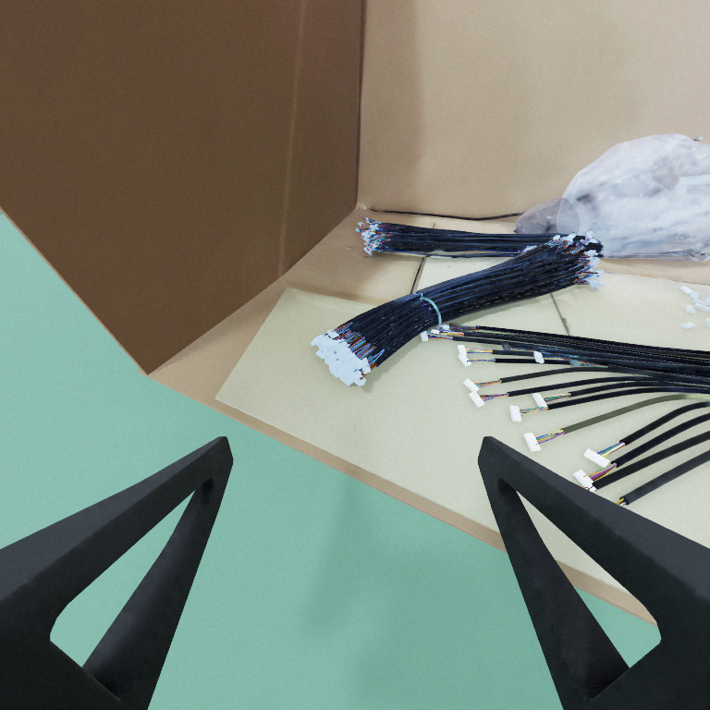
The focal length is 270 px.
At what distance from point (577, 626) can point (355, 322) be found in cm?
23.1

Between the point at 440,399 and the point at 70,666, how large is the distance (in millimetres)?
234

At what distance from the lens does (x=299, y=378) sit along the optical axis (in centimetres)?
26.0

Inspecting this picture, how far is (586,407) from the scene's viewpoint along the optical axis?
0.237m

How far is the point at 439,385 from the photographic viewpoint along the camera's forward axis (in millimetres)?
254

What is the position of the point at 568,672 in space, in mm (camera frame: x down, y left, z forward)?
(77, -52, 65)

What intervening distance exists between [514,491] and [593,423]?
19.3cm

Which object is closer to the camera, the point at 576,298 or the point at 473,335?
the point at 473,335

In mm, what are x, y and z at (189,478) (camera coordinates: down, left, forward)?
(37, 50, 81)

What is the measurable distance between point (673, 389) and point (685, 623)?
0.311 meters

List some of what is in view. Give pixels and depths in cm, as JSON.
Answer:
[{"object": "cable", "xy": [479, 326], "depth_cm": 30.5}]

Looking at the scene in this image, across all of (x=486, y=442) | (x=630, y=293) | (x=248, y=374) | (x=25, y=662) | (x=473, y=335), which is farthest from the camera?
(x=630, y=293)

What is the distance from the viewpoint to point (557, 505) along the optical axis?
67mm

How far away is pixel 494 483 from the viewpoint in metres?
0.095

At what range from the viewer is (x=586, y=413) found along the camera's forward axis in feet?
0.762

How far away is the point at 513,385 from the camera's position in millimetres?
253

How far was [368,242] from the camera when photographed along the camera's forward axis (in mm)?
441

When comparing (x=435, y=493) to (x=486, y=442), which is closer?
(x=486, y=442)
